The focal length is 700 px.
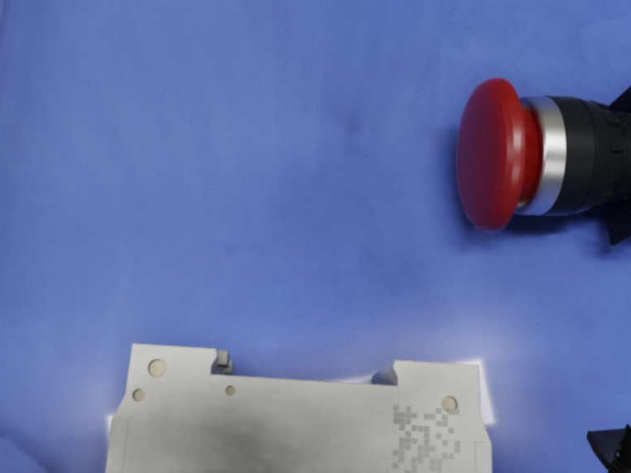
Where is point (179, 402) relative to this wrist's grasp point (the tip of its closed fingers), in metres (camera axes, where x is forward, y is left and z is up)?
(0.018, 0.022, 0.010)

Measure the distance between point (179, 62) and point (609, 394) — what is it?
0.14 metres

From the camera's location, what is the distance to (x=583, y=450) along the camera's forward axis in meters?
0.17

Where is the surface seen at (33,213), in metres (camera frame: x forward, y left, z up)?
(0.185, 0.075, 0.006)

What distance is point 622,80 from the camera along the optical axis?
205 millimetres

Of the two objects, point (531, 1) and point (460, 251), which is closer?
point (460, 251)

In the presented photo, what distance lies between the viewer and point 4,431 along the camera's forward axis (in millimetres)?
169

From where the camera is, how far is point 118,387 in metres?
0.17

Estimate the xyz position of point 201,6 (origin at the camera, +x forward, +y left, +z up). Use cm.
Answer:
(20.6, 3.3, 6.7)

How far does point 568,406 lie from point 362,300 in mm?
57

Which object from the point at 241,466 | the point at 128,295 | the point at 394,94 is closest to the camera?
the point at 241,466

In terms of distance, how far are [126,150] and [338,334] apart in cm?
7.7

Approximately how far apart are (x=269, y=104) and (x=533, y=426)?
0.358 feet

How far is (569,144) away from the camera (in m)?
0.16

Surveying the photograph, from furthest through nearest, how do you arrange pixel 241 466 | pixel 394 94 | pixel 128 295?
pixel 394 94 > pixel 128 295 > pixel 241 466

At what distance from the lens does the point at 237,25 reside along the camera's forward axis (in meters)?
0.20

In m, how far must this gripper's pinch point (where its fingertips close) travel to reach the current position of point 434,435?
0.03

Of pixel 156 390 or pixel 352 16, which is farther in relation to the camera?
pixel 352 16

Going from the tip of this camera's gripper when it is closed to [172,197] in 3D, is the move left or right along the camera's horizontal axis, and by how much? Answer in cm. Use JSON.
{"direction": "left", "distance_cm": 3.3}

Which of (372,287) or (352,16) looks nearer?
(372,287)

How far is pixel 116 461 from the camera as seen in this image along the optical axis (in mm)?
134

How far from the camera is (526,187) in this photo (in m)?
0.17

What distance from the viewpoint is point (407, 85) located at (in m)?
0.20

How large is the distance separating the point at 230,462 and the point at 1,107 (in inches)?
4.80

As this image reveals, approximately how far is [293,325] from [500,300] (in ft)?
0.18

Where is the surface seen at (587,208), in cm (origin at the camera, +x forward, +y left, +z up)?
(17.3, -6.5, 0.7)
